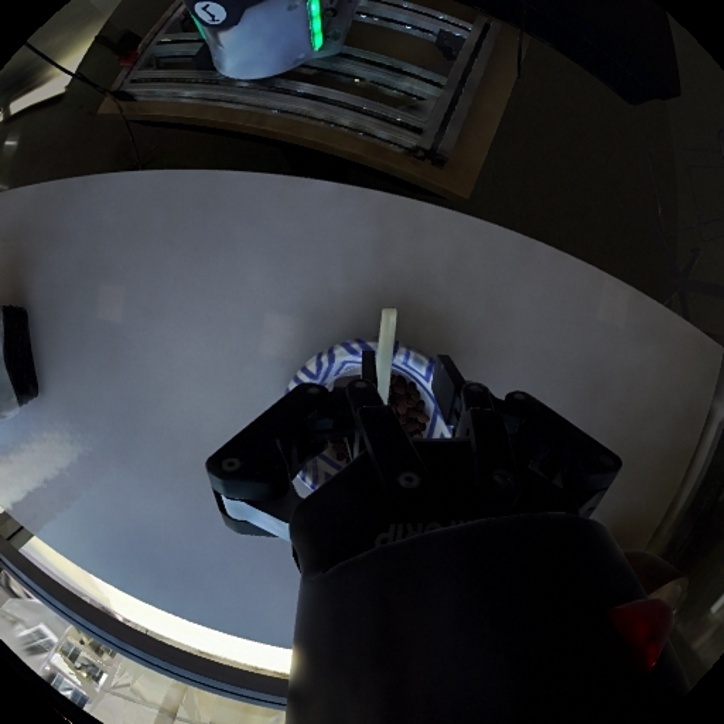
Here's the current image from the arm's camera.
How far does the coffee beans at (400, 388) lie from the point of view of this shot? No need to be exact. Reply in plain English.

Relative to the camera, the coffee beans at (400, 388) sits at a depth of 27 centimetres.

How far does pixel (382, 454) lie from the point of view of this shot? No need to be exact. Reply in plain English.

Relative to the camera, pixel (382, 454) sits at a depth of 8 centimetres.

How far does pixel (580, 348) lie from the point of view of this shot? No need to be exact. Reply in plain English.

Relative to the camera, pixel (580, 348) sits at a depth of 28 centimetres.

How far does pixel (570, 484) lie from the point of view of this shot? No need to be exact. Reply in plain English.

Relative to the camera, pixel (570, 484) sits at a depth of 8 centimetres.

